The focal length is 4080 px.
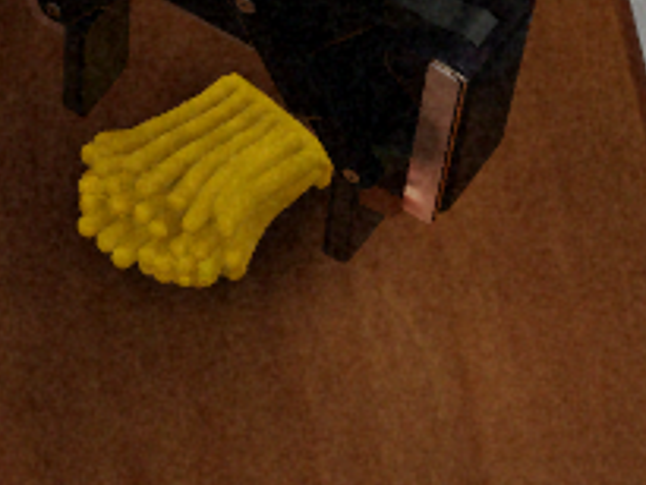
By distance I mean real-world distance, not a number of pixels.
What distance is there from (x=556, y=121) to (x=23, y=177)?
0.465 ft

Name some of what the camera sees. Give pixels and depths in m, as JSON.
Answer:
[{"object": "yellow toy", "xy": [187, 181], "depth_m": 1.025}]

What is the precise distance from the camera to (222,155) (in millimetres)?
1037

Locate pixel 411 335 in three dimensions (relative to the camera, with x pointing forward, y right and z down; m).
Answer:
(1.036, 0.022, 0.024)

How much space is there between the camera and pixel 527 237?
1056 millimetres

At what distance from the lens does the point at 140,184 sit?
102.4 centimetres

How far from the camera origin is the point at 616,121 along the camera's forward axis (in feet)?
3.544

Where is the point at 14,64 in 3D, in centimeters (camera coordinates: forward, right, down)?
(107.3, -8.1, -4.7)

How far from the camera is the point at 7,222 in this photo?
1045 millimetres

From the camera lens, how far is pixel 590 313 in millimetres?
1045

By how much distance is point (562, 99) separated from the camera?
42.63 inches

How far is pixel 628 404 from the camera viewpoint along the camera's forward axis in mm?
1030
